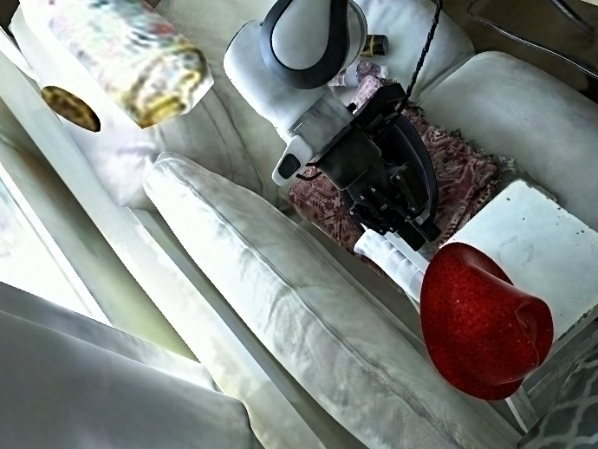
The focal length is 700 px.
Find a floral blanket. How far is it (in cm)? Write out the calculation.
Position in the image: (171, 68)
Opposite edges: (78, 85), (149, 4)
Size in the image = √((149 − 78)² + (85 − 4)²) = 108 px
True size ≈ 24.8 cm
Depth = focal length × true size ÷ size in the image = 700 × 24.8 ÷ 108 = 160.7 cm
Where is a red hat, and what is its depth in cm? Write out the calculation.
Position in the image: (476, 338)
Opposite edges: (422, 282), (532, 370)
Size in the image = √((532 − 422)² + (370 − 282)²) = 141 px
True size ≈ 19.5 cm
Depth = focal length × true size ÷ size in the image = 700 × 19.5 ÷ 141 = 96.8 cm
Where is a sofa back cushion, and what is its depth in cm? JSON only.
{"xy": [383, 409], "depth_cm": 111.1}
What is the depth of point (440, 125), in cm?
157.2
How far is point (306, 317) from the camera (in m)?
1.225
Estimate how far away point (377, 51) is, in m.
1.764
